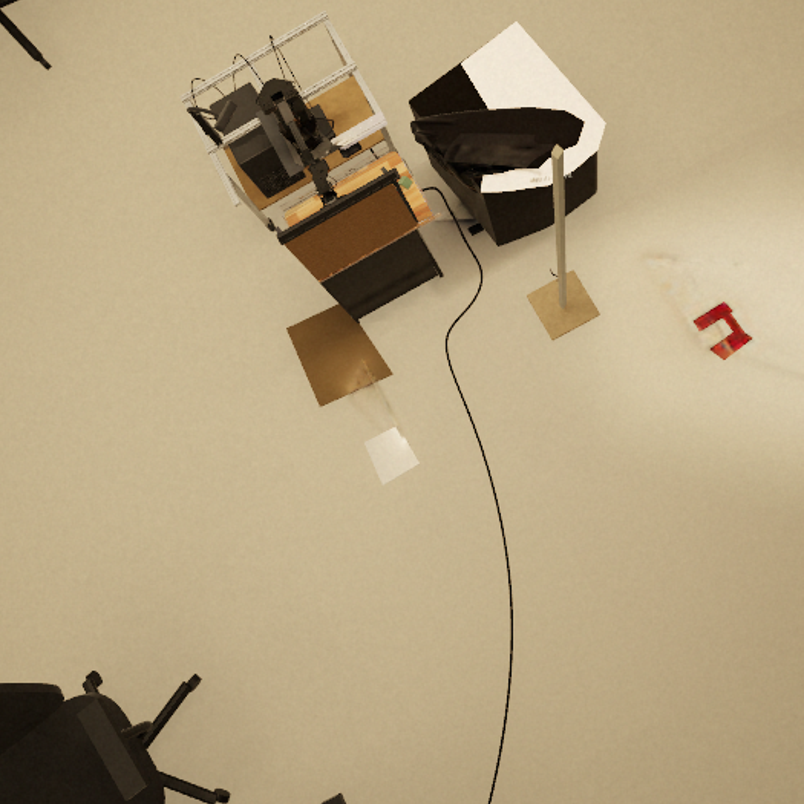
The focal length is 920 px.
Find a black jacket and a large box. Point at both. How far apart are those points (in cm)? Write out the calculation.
Black jacket: at (484, 140), depth ≈ 273.3 cm
Large box: at (498, 71), depth ≈ 281.1 cm
Gap in the image plane ≈ 23.5 cm
Depth gap = 281.1 - 273.3 = 7.8 cm
Total distance = √(gap in the image plane² + depth gap²) = √(23.5² + 7.8²) = 24.8 cm
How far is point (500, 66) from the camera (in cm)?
281.3
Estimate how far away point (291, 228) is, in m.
2.36
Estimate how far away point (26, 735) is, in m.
2.71
